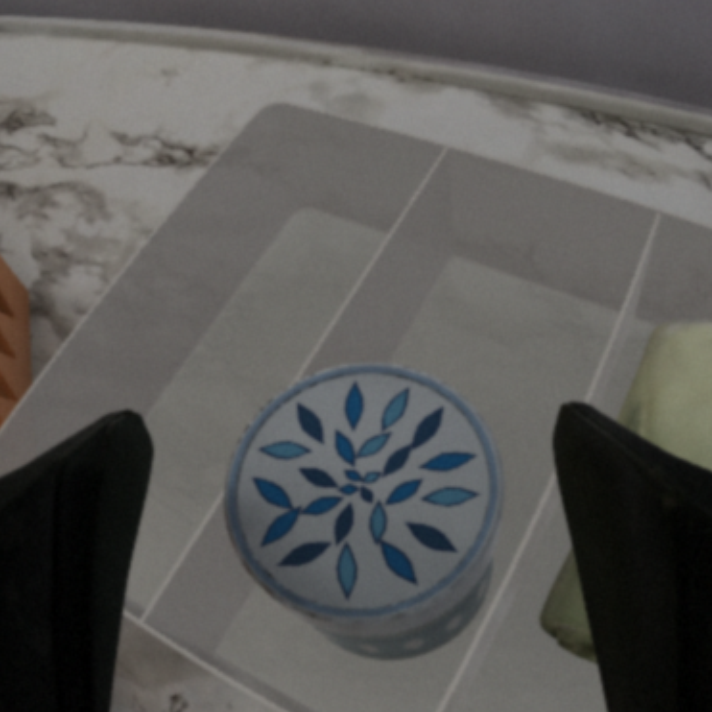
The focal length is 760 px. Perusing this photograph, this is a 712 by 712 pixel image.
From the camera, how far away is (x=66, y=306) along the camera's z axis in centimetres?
30.3

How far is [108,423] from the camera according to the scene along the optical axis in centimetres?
13.3

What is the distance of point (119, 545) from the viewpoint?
0.134 metres

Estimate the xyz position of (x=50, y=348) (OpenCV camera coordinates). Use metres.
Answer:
(-0.124, -0.001, 0.293)

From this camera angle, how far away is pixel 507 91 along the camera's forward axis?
0.332 metres

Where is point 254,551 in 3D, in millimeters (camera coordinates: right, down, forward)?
(-23, 44, 164)

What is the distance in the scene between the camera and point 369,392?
181mm

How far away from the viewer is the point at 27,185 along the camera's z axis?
0.348 meters

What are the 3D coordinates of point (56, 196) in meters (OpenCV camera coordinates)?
(-0.144, -0.074, 0.340)

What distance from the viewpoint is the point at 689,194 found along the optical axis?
28.6 cm

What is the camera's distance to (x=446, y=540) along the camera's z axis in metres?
0.160

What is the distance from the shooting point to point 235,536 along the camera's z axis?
0.545 feet
